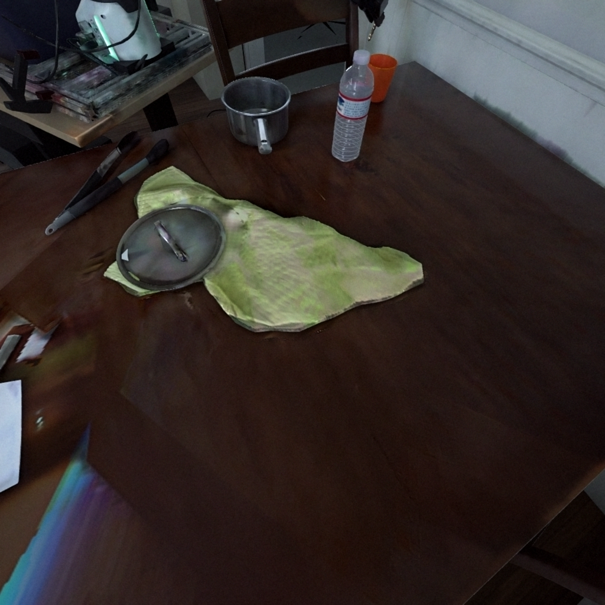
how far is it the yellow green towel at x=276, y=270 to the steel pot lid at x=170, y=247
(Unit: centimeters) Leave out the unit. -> 19.7
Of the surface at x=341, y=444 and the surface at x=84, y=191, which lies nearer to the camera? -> surface at x=341, y=444
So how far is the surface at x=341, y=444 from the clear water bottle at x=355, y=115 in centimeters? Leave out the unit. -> 58.8
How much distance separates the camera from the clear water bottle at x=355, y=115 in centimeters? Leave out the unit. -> 56.5
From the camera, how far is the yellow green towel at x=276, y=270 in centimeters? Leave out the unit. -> 48.4
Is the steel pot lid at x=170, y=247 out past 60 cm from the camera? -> No
